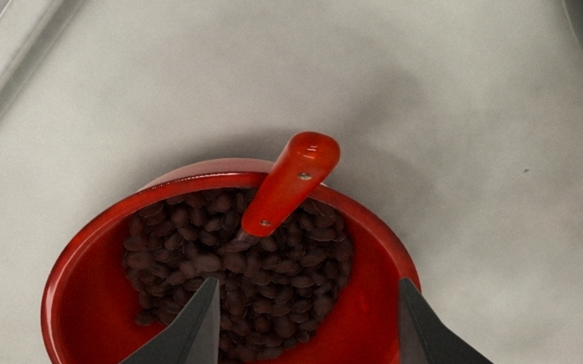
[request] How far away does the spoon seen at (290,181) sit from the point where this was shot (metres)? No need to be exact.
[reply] In this image, the depth of the spoon seen at (290,181) is roughly 0.29 metres.
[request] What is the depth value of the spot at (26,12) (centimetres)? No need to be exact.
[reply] From the lens, the spot at (26,12) is about 31 centimetres away.
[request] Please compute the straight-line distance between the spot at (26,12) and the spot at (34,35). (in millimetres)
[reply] As the crow flies, the spot at (26,12) to the spot at (34,35) is 17 millimetres.
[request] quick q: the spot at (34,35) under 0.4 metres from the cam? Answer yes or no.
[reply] Yes
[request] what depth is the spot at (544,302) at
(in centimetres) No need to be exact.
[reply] Seen from the camera, the spot at (544,302) lies at a depth of 46 centimetres.
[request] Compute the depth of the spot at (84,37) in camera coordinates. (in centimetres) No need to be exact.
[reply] The spot at (84,37) lies at roughly 35 centimetres from the camera.
